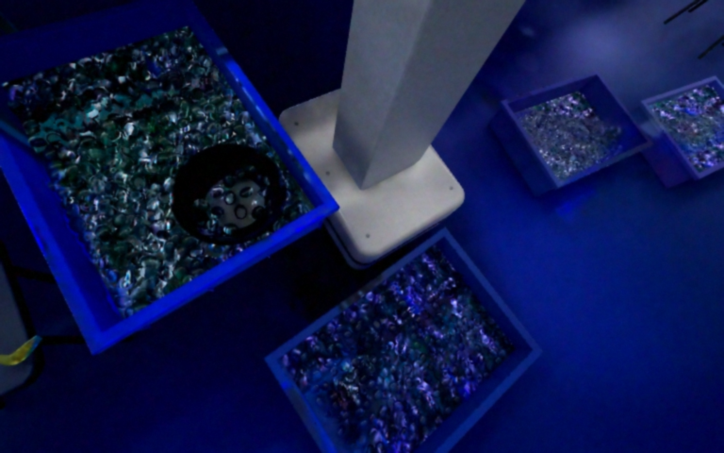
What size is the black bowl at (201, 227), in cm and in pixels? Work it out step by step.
Real size ≈ 19.8 cm
Opposite edges: (169, 194), (286, 194)
Apparent size = 286 − 169 = 117 px
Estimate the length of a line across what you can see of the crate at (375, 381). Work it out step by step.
Real size ≈ 59.9 cm
Opposite edges: (311, 436), (501, 299)
Apparent size = √((501 − 311)² + (436 − 299)²) = 234 px
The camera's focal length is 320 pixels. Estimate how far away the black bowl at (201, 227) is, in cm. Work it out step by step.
Depth = focal length × real size / apparent size = 320 × 19.8 / 117 = 54.2 cm
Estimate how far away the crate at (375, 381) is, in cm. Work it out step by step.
Depth = focal length × real size / apparent size = 320 × 59.9 / 234 = 81.9 cm
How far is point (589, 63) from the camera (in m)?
1.72
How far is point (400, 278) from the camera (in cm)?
92.9
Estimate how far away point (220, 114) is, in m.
0.66
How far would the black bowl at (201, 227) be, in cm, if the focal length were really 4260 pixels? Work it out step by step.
Depth = focal length × real size / apparent size = 4260 × 19.8 / 117 = 720.9 cm
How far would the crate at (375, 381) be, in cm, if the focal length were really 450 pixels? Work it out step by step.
Depth = focal length × real size / apparent size = 450 × 59.9 / 234 = 115.2 cm
